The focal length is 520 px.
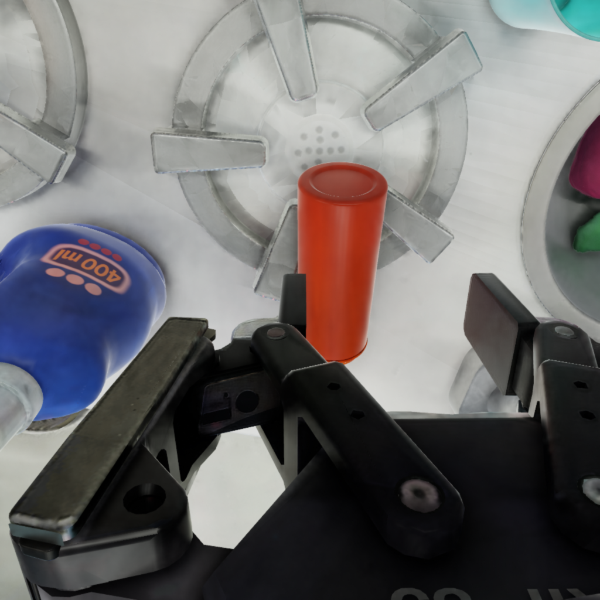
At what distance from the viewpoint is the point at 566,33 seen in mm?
170

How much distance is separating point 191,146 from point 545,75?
15.7 centimetres

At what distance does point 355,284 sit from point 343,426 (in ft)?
0.448

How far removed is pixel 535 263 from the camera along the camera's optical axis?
265 millimetres

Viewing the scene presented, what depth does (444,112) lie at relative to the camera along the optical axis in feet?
0.730

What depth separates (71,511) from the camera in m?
0.069

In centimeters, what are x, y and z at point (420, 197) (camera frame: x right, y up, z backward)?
(5.6, 4.8, -24.2)

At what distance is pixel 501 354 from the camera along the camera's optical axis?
141 millimetres

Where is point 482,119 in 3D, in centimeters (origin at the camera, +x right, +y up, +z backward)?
(8.3, 8.2, -23.6)

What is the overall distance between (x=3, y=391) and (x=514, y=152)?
231 millimetres

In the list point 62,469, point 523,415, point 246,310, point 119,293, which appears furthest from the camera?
point 246,310

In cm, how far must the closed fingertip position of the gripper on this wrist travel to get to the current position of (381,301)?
10.8

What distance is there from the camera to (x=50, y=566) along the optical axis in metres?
0.069

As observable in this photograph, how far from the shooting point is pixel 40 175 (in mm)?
218

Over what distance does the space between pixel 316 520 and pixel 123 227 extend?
212mm

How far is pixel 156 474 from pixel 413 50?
0.197 metres

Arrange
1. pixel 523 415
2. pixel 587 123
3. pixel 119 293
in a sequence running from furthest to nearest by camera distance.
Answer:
pixel 587 123, pixel 119 293, pixel 523 415

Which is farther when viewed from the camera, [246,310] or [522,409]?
[246,310]

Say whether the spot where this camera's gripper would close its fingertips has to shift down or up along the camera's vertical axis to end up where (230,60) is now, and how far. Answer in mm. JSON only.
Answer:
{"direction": "up", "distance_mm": 99}

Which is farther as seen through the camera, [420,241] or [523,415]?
[420,241]

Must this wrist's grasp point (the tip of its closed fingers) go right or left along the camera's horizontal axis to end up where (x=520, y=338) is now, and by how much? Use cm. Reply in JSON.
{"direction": "right", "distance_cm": 2.8}

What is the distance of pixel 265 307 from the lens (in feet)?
0.910

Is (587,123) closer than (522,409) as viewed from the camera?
No

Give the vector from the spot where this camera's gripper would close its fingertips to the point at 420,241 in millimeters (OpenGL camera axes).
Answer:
(27, 25, -64)

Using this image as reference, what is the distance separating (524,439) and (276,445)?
0.054m

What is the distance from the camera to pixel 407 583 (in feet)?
0.218

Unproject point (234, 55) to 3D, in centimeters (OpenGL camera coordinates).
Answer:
(-2.7, 10.2, -21.6)
